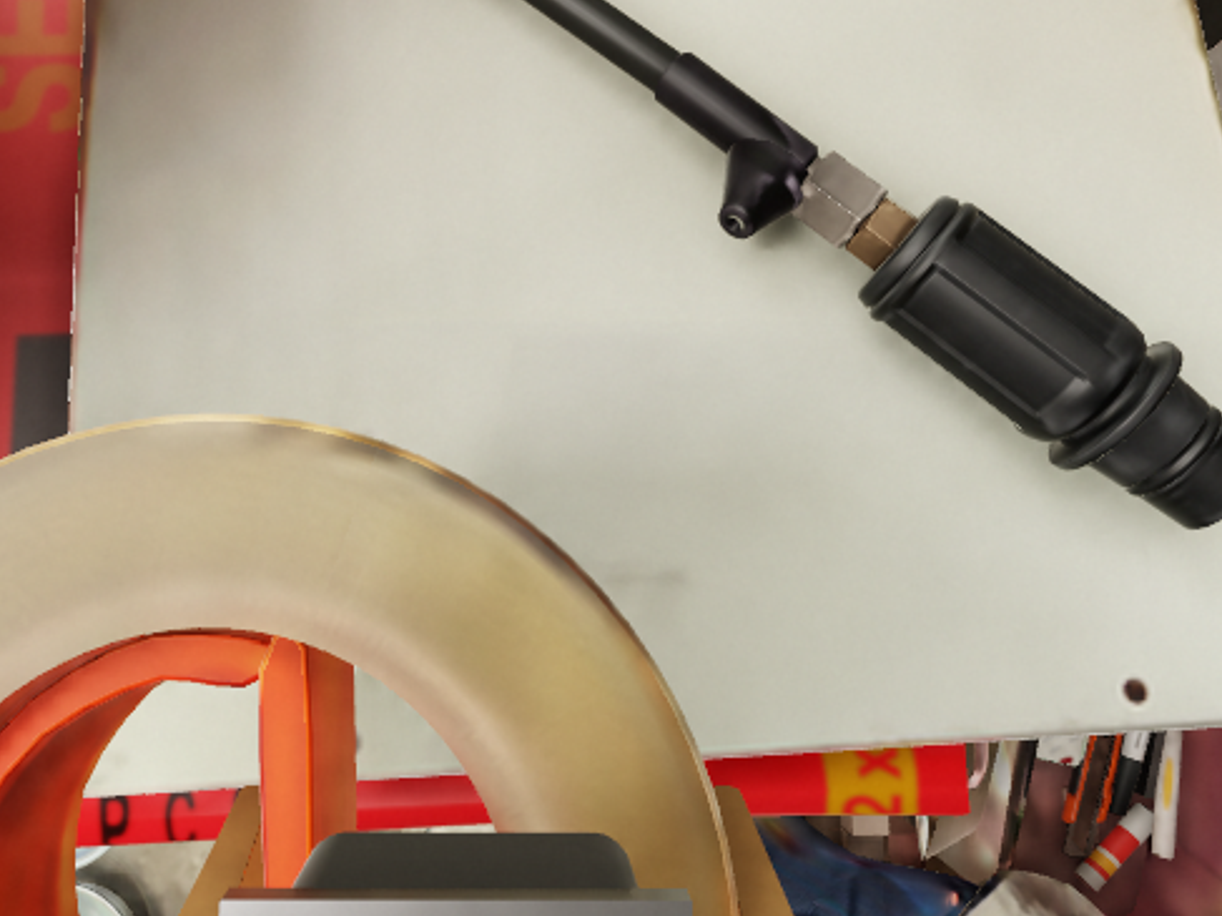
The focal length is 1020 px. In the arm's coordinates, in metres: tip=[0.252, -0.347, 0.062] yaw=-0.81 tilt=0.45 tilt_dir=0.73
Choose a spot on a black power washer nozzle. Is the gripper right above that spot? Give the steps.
Black power washer nozzle: at (997, 330)
Spot straight below the gripper: (495, 698)
Offset right in the picture ≈ 0.119 m
Offset up in the picture ≈ 0.088 m
Picture right, in the arm's axes = (cos(yaw), sin(yaw)) = (cos(-0.81), sin(-0.81)) = (0.689, -0.724)
Picture up, in the arm's axes = (-sin(yaw), cos(yaw)) = (0.724, 0.689)
Move = offset right × picture right + offset up × picture up = 0.119 × (0.689, -0.724) + 0.088 × (0.724, 0.689) = (0.146, -0.026) m
Target = tip + move = (0.252, -0.347) + (0.146, -0.026) = (0.398, -0.373) m
Length of the move = √(0.146² + (-0.026)²) = 0.148 m
Lined up (within 0.02 m)? 0.148 ≥ 0.02, so no
